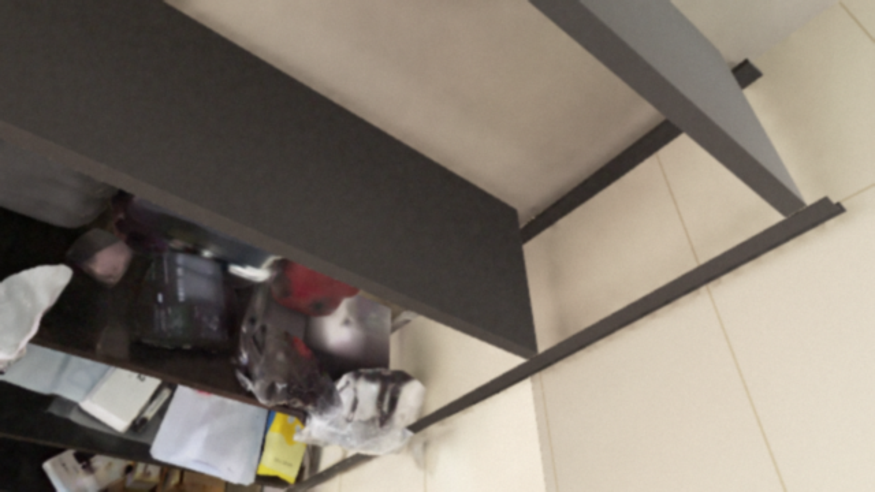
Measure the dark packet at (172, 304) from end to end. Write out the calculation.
Actual size ≈ 16.5 cm
Endpoints: (138, 297), (237, 317)
Apparent size = √((237 − 138)² + (317 − 297)²) = 101 px
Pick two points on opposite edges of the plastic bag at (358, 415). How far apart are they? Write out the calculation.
Actual size ≈ 14.6 cm
Endpoints: (353, 450), (366, 369)
Apparent size = √((366 − 353)² + (450 − 369)²) = 82 px
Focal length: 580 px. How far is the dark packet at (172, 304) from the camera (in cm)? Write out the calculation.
Depth = focal length × actual size / apparent size = 580 × 16.5 / 101 = 94.8 cm
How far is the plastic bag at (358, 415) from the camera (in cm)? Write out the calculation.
Depth = focal length × actual size / apparent size = 580 × 14.6 / 82 = 103.3 cm
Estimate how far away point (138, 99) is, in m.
0.654
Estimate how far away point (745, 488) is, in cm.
66.6
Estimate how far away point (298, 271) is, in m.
1.059
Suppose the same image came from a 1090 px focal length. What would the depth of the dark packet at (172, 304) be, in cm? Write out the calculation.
Depth = focal length × actual size / apparent size = 1090 × 16.5 / 101 = 178.1 cm
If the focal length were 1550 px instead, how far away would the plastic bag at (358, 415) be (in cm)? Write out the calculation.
Depth = focal length × actual size / apparent size = 1550 × 14.6 / 82 = 276.0 cm
